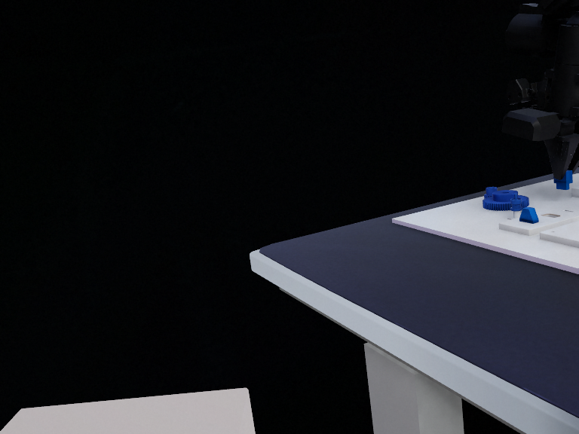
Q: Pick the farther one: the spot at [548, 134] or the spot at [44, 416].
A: The spot at [548, 134] is the farther one.
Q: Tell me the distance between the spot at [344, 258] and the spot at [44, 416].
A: The distance is about 36.2 cm.
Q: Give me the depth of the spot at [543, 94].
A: Looks like 75.2 cm.
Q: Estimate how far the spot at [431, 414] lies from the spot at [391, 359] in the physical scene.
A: Roughly 5.9 cm in a straight line.
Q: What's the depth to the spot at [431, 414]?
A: Estimated at 51.0 cm.
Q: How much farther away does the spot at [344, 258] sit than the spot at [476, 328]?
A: That's about 23.0 cm.
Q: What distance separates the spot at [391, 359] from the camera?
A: 52.7 cm from the camera.
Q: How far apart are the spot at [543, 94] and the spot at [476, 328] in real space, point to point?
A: ~42.3 cm
